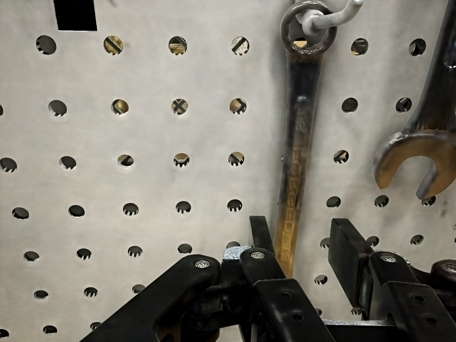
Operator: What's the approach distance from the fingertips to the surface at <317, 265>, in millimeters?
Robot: Roughly 29 millimeters
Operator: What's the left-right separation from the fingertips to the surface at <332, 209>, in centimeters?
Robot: 2.2 centimeters right
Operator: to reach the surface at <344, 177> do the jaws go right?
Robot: Yes
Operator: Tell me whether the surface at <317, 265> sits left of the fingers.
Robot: No
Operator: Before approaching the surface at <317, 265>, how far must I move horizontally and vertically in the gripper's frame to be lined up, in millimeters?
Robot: 18 millimeters right, then 31 millimeters down
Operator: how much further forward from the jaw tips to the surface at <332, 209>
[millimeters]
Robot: Roughly 23 millimeters
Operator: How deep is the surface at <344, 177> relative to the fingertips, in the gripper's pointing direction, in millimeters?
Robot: Roughly 20 millimeters
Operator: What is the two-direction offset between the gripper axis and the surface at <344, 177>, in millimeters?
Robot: 26 millimeters right, then 22 millimeters up
